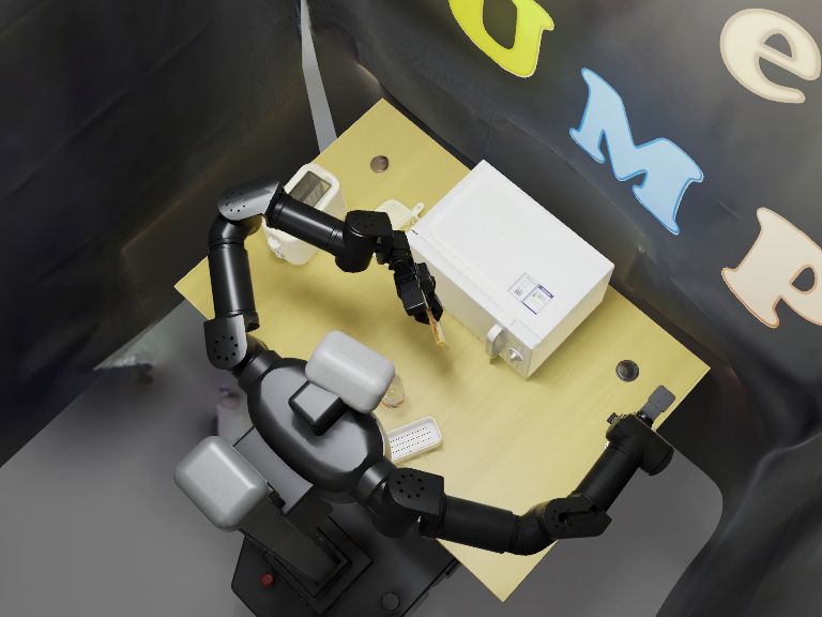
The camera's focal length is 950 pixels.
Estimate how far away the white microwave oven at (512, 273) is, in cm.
240.3
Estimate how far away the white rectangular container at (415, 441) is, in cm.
239.0
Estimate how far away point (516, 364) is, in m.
2.42
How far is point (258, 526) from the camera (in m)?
1.76
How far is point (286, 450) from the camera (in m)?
1.82
